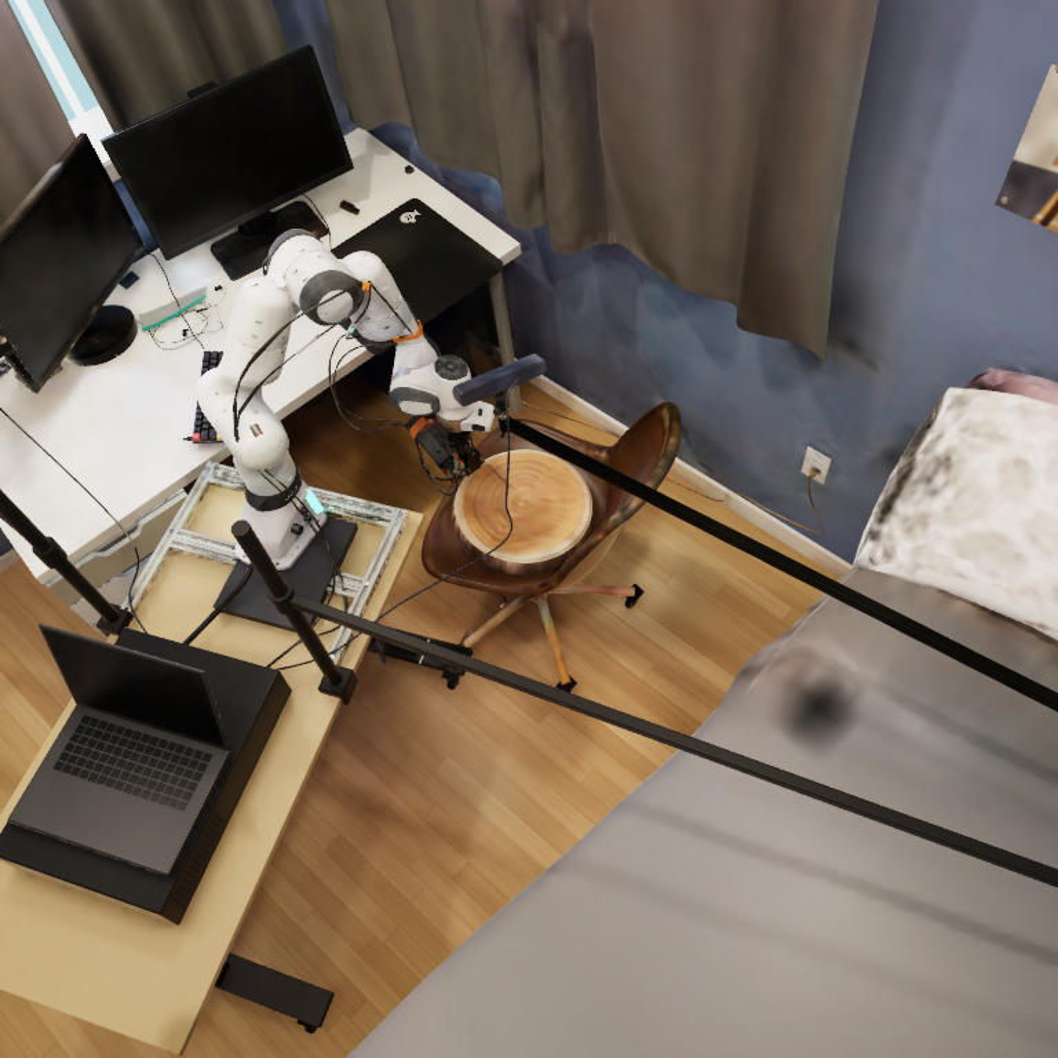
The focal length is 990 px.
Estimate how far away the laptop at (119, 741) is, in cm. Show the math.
True span ≈ 37.5 cm
Endpoints: (89, 849), (145, 654)
Span in the image = √((145 − 89)² + (849 − 654)²) = 203 px
Depth = focal length × true span / span in the image = 990 × 37.5 / 203 = 182.9 cm
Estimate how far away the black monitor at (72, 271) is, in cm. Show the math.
True span ≈ 54.3 cm
Endpoints: (72, 143), (72, 363)
Span in the image = 363 − 143 = 220 px
Depth = focal length × true span / span in the image = 990 × 54.3 / 220 = 244.3 cm
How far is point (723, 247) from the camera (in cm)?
220.7
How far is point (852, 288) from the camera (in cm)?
212.8
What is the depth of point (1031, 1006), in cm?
155.9
